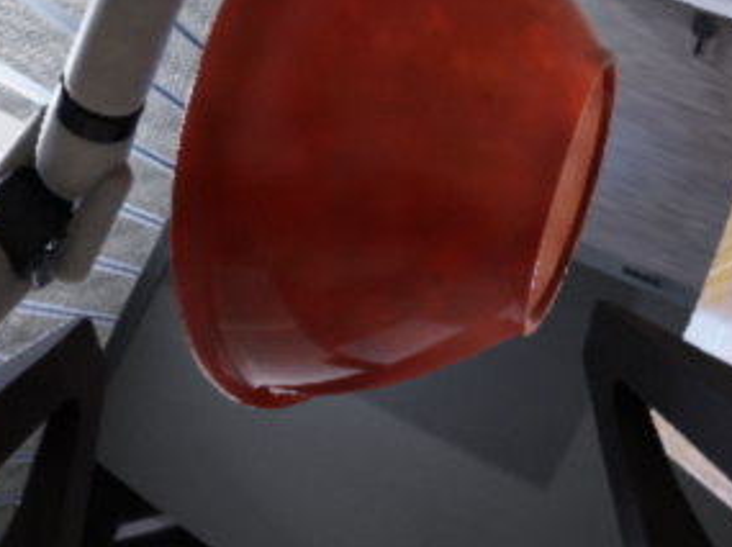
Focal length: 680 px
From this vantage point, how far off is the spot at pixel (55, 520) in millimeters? approx. 96 millimetres
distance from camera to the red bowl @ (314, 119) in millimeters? approx. 116 millimetres
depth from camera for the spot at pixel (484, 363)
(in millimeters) approx. 2010 millimetres
